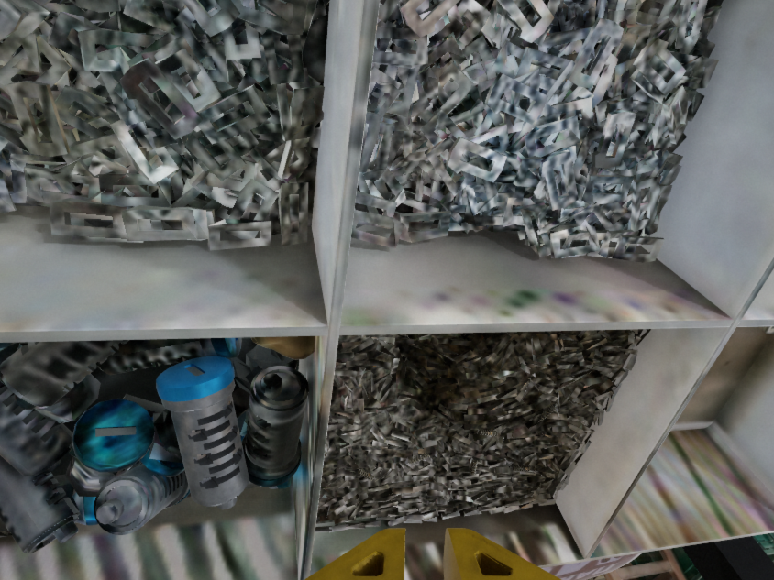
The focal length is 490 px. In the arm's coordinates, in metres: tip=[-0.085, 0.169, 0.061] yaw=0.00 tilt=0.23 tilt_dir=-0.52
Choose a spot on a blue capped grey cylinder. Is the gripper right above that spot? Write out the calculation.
Blue capped grey cylinder: at (220, 448)
Where the gripper would land: (390, 413)
Gap right in the picture: about -0.039 m
Gap up in the picture: about 0.014 m (as if seen from straight overhead; perspective puts the point's pixel below the landing spot)
Picture right, in the arm's axes = (cos(yaw), sin(yaw)) = (cos(0.00), sin(0.00)) = (1.000, 0.000)
Picture up, in the arm's axes = (-sin(yaw), cos(yaw)) = (0.000, 1.000)
Move = gap right * picture right + gap up * picture up = -0.039 * (1.000, 0.000) + 0.014 * (0.000, 1.000) = (-0.039, 0.014) m
Target = tip + move = (-0.085, 0.169) + (-0.039, 0.014) = (-0.124, 0.183) m
Distance to move = sqrt((-0.039)^2 + 0.014^2) = 0.041 m
Lined up (within 0.02 m)? 0.041 >= 0.02, so no
